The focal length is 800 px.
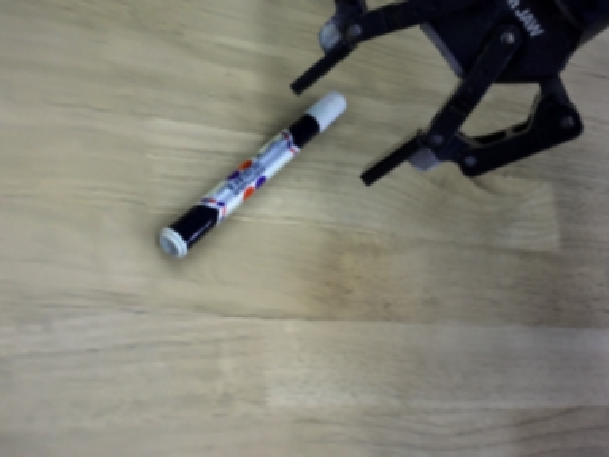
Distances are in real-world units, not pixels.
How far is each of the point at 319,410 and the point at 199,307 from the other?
0.08 m

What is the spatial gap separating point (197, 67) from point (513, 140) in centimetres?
16.9

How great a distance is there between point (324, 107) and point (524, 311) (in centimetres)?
18.8

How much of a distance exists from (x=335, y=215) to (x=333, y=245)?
0.02m

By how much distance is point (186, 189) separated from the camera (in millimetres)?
406

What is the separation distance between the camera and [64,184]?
14.61 inches

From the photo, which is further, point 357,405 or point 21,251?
point 357,405

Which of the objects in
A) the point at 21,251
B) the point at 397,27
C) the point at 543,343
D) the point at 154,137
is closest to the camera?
the point at 21,251

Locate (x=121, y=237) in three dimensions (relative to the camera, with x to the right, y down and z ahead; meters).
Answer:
(-0.087, 0.004, 0.380)

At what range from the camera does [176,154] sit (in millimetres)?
409

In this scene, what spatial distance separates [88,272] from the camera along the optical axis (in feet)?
1.20

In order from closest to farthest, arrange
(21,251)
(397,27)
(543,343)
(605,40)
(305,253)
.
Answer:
(21,251)
(397,27)
(305,253)
(543,343)
(605,40)

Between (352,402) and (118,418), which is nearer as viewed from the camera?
(118,418)

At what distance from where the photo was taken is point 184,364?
380mm

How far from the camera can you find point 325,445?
1.348 feet

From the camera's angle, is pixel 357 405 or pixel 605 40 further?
pixel 605 40

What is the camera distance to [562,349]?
52.7 centimetres

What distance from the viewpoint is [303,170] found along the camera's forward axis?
0.45 m

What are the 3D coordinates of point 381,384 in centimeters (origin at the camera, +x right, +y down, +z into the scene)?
(4.2, 8.5, 44.0)

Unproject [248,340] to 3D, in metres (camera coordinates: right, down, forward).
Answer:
(-0.028, 0.056, 0.402)

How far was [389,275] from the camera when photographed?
0.46m

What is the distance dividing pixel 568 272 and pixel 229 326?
265 mm

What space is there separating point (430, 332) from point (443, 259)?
0.157 ft
